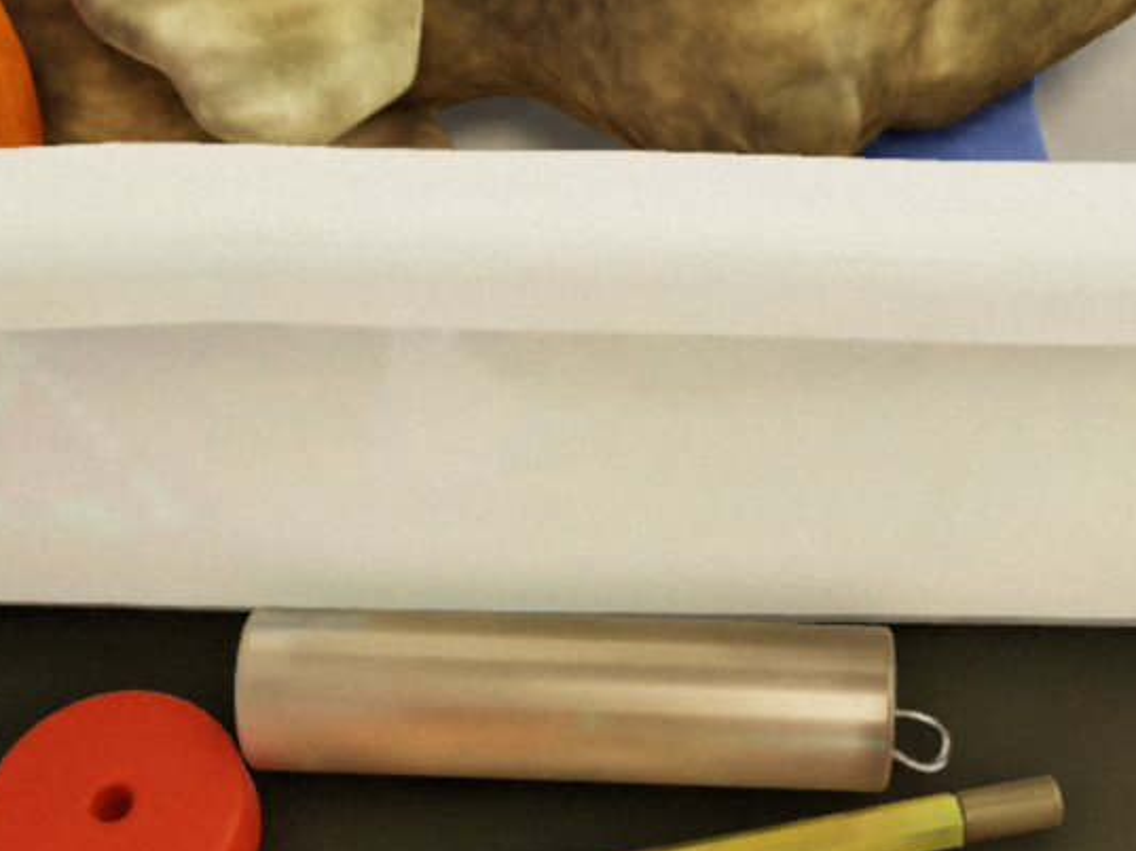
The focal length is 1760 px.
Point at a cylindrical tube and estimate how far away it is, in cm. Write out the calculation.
Location: (601, 729)
Endpoints: (234, 687), (909, 709)
Size in the image = sqrt((909 - 234)^2 + (709 - 687)^2) = 675 px
Actual size ≈ 8.6 cm
Distance from the camera = focal length * actual size / size in the image = 1760 * 8.6 / 675 = 22.4 cm
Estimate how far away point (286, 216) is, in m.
0.161
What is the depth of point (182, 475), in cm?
21.5
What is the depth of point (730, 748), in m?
0.226
